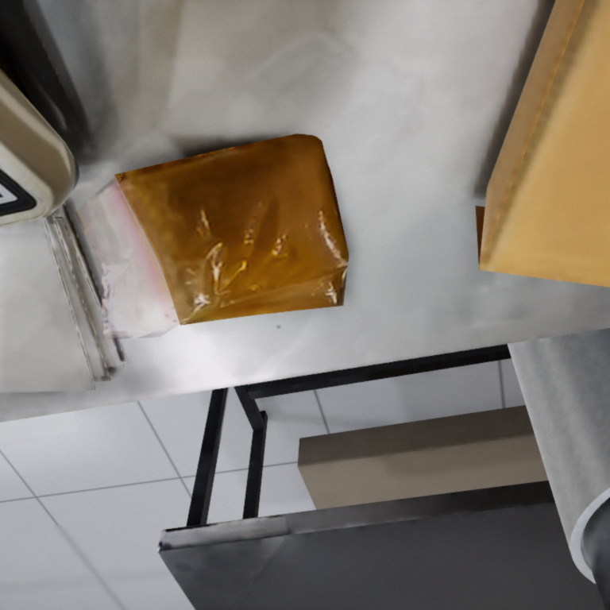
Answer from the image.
### Work out how far the sauce bag @ (x=256, y=237) is from the camera's viewpoint. No need to be exact.
0.28 m

### How do pixel (x=221, y=588) and pixel (x=302, y=349) compare, which is closer to the camera?
Pixel (x=302, y=349)

### How far is the sauce bag @ (x=256, y=237) from pixel (x=526, y=295)? No need to be exact.
0.13 m

### I'd like the distance from the camera to pixel (x=260, y=438). No need to be exact.
1.55 m

### Let me know how far beyond pixel (x=100, y=43) pixel (x=526, y=295) sits along the viewing direction. No need to be exact.
0.06 m

